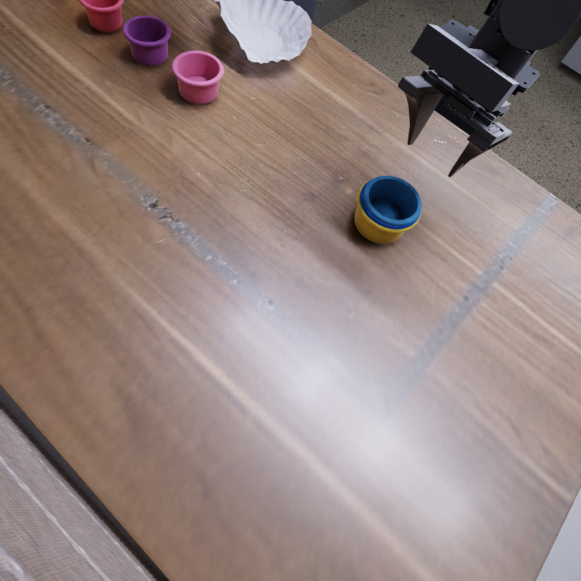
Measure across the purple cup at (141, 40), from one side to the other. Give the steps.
True size ~ 5.4 cm
Edges: (128, 40), (167, 40)
Size in pixels = 167 - 128 = 39 px
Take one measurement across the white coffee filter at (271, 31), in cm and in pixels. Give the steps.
True size ~ 13.3 cm
Edges: (230, 31), (311, 31)
Size in pixels = 311 - 230 = 81 px
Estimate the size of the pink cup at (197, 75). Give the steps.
True size ~ 7.6 cm
Edges: (197, 50), (197, 103)
Size in pixels = 103 - 50 = 53 px
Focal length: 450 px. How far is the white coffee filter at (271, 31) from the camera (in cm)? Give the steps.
Distance from the camera = focal length * true size / size in pixels = 450 * 13.3 / 81 = 73.9 cm
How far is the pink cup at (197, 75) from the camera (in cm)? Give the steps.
Distance from the camera = focal length * true size / size in pixels = 450 * 7.6 / 53 = 64.5 cm
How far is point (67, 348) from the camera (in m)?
0.48
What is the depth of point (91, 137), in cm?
61.8
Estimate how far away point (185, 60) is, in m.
0.67
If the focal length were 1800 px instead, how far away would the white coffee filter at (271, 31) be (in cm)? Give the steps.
Distance from the camera = focal length * true size / size in pixels = 1800 * 13.3 / 81 = 295.6 cm
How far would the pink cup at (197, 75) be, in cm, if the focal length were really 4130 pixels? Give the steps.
Distance from the camera = focal length * true size / size in pixels = 4130 * 7.6 / 53 = 592.2 cm
